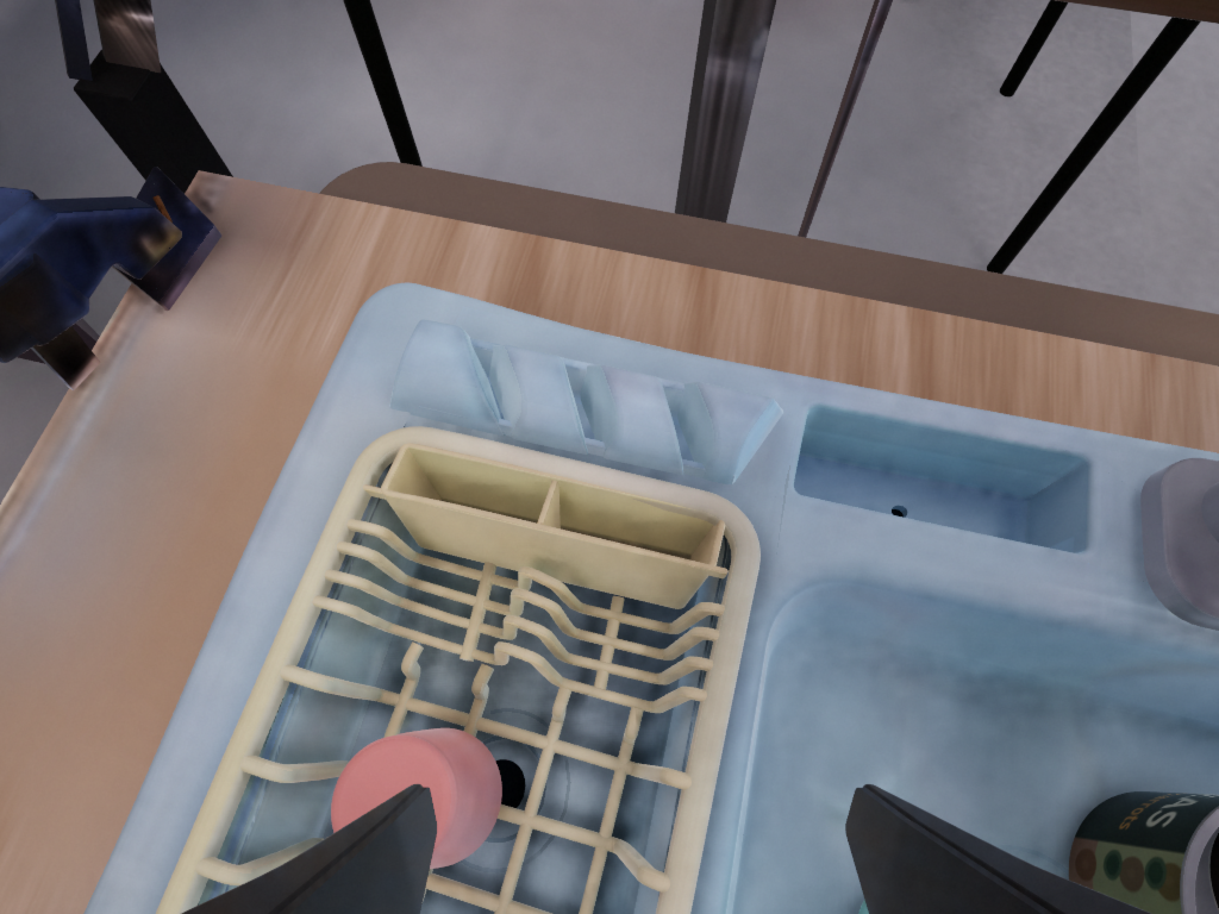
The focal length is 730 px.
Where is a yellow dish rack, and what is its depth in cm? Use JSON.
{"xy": [488, 501], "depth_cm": 26.3}
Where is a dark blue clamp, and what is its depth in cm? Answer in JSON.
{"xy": [51, 250], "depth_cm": 30.2}
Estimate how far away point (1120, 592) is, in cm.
22.4
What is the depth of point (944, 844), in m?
0.086
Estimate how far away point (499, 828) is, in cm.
25.0
